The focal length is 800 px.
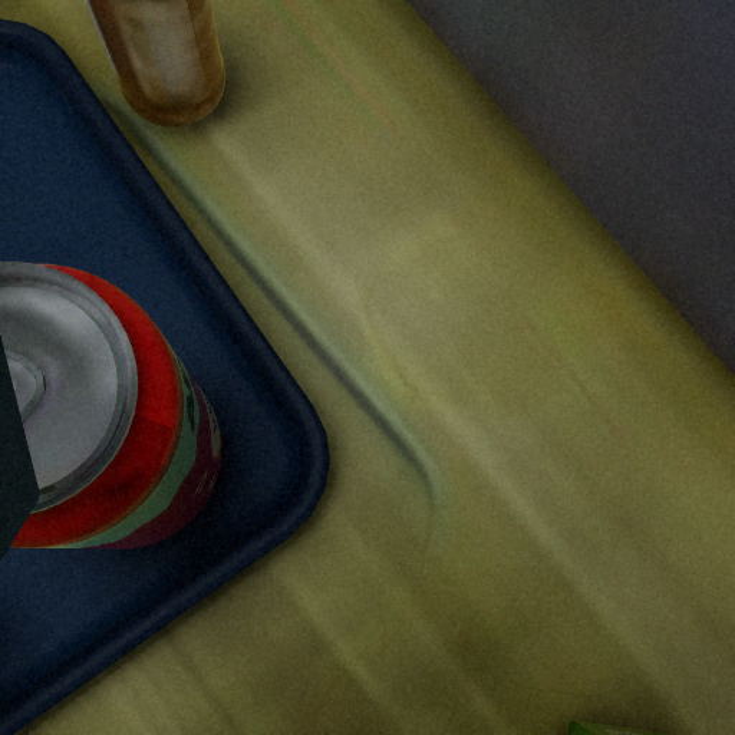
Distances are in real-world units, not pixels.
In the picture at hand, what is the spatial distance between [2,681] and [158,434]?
0.134 metres

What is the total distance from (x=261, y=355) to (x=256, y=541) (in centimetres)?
6.0

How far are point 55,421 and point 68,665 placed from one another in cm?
11.9

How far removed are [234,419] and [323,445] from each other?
3.3cm

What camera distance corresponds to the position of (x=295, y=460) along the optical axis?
0.868 ft

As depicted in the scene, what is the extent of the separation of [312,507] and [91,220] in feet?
0.418

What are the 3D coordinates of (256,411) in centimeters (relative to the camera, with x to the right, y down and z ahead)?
(-3.7, 1.5, 26.9)

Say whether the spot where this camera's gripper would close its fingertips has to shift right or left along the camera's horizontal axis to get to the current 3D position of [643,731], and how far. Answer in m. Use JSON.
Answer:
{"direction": "right", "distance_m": 0.086}

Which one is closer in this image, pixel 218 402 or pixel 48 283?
pixel 48 283

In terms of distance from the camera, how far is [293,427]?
0.263m

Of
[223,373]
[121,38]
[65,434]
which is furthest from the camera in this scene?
[223,373]

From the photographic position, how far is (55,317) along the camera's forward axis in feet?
0.531

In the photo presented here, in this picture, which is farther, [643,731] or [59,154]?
[59,154]

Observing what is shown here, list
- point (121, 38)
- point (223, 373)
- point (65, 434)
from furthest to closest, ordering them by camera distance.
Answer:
point (223, 373) > point (121, 38) > point (65, 434)

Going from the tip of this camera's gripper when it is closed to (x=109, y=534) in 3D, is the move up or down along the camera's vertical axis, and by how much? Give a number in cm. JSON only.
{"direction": "down", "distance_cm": 3.8}

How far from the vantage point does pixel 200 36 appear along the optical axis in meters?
0.255

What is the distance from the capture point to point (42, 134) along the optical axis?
0.287m

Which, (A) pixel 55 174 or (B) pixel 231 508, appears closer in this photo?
(B) pixel 231 508

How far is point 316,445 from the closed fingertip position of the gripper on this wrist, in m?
0.190

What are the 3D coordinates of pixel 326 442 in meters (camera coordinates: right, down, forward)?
(-0.013, 0.024, 0.259)

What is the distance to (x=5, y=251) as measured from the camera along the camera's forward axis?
0.907ft

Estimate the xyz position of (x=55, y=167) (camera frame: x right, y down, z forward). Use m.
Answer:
(-0.111, -0.071, 0.284)

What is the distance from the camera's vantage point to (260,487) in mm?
263

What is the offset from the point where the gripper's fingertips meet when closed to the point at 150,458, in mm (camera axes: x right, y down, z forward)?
(-47, 19, 95)

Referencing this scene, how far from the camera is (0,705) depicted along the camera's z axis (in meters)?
0.241

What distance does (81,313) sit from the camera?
0.162 m
